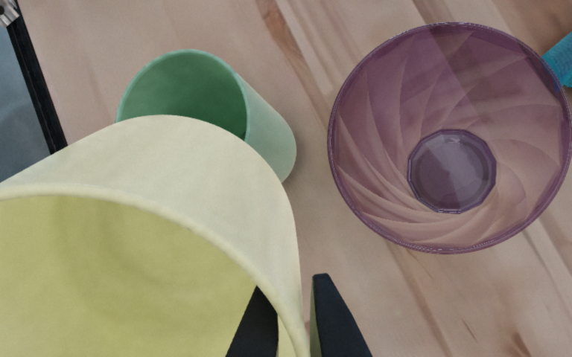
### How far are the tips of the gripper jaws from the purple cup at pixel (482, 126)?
218mm.

